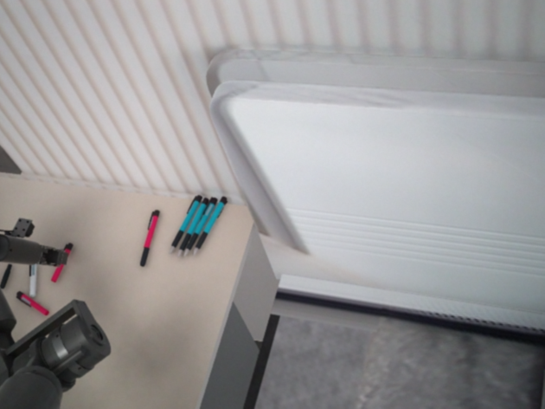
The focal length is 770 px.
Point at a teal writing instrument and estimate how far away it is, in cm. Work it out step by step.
Location: (196, 220)
Edge pixels: (178, 257), (207, 198)
Apparent span = √((207 - 178)² + (257 - 198)²) = 66 px
Actual span ≈ 12.9 cm
Distance from the camera = focal length × actual span / apparent span = 770 × 12.9 / 66 = 150.5 cm
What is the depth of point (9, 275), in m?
1.497
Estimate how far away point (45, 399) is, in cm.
84.7
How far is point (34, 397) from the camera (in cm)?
83.3
